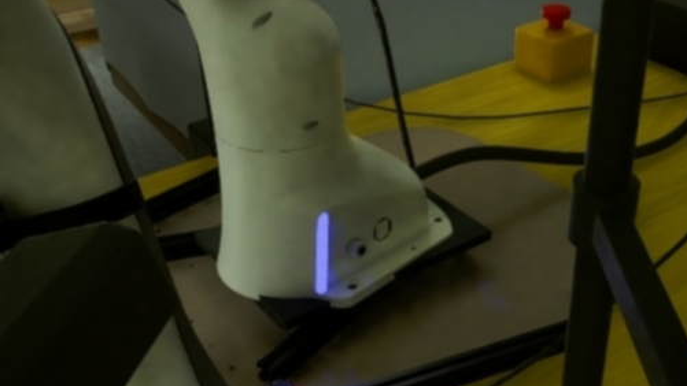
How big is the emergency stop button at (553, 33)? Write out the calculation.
Actual span ≈ 10.5 cm
Opposite edges: (553, 4), (553, 82)
Span in the image = 82 − 4 = 78 px
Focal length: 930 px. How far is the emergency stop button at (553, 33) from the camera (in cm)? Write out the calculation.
Distance = focal length × actual span / span in the image = 930 × 10.5 / 78 = 125.2 cm
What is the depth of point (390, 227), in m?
0.852
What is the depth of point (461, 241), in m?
0.885
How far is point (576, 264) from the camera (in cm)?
60.4
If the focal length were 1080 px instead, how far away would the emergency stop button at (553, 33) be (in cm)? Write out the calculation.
Distance = focal length × actual span / span in the image = 1080 × 10.5 / 78 = 145.4 cm
